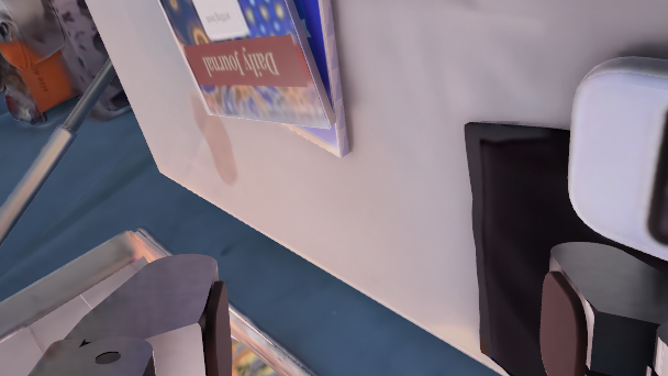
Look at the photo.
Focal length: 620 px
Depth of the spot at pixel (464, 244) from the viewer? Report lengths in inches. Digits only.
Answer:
12.7
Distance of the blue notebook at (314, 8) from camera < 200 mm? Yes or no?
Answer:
No
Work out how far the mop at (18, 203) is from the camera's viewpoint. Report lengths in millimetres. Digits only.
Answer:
1114
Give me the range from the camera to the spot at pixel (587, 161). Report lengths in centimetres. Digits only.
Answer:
21.4
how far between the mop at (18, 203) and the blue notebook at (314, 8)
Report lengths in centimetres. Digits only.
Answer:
98.9
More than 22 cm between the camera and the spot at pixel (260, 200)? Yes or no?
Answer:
Yes
